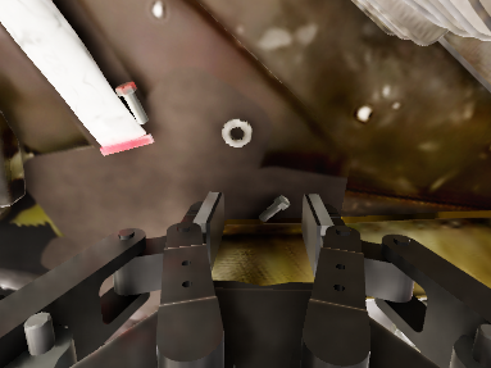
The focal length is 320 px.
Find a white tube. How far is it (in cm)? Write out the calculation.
Position in the image: (41, 16)
Endpoints: (16, 41), (57, 8)
Span in the image = sqrt((57 - 16)^2 + (41 - 8)^2) = 53 px
True span: about 2.2 cm
Depth = focal length * true span / span in the image = 320 * 2.2 / 53 = 13.3 cm
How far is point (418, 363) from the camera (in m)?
0.062
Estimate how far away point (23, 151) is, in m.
0.171
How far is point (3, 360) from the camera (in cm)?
6.6
